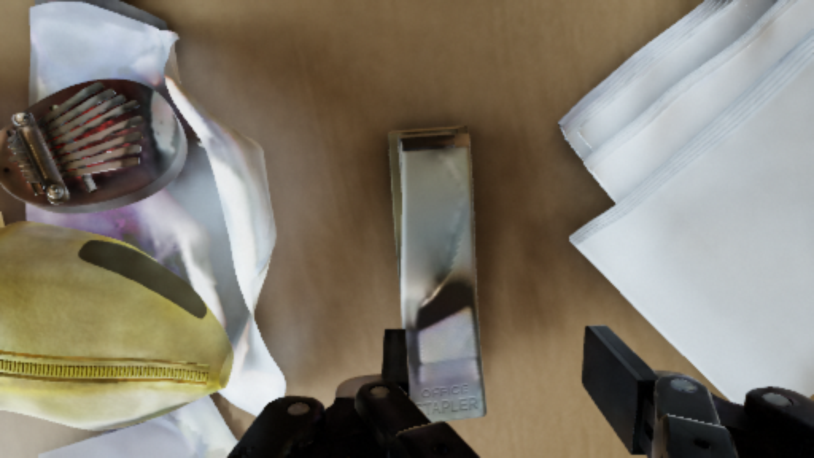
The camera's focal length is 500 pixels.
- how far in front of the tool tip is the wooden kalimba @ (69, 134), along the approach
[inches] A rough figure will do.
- It's 2 in.
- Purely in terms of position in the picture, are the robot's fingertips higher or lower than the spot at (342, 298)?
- The robot's fingertips are lower in the picture.
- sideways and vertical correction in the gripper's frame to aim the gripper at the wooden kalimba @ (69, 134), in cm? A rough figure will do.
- Move the gripper 17 cm to the left and 7 cm up.
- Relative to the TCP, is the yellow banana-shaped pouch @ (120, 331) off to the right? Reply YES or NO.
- NO
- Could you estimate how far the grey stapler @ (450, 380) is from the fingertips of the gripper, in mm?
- I'd put it at 56 mm.
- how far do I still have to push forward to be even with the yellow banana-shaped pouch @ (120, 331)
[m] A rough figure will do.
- Roughly 0.04 m.
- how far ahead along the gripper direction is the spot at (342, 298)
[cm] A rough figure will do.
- Around 9 cm forward.
